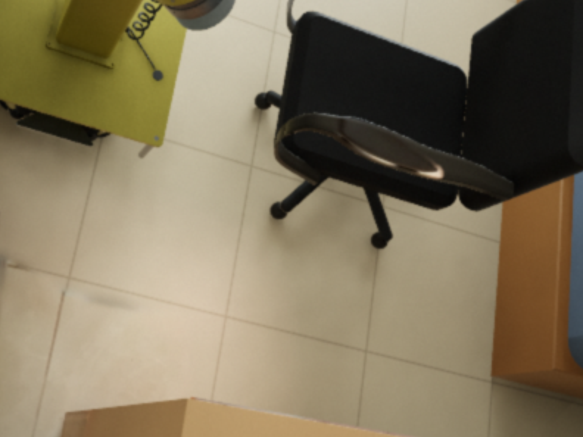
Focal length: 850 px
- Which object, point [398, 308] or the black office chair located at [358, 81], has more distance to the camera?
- I'd go with point [398, 308].
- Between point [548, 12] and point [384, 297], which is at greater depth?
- I think point [384, 297].
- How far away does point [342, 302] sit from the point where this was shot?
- Point [342, 302] sits about 2.5 m away.
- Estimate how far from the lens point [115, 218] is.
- Looks like 2.3 m.
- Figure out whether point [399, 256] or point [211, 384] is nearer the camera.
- That would be point [211, 384].
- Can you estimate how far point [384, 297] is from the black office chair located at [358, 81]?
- Just about 0.7 m.
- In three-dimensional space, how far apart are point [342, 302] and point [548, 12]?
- It's about 1.0 m.
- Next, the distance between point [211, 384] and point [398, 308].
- Approximately 0.7 m.
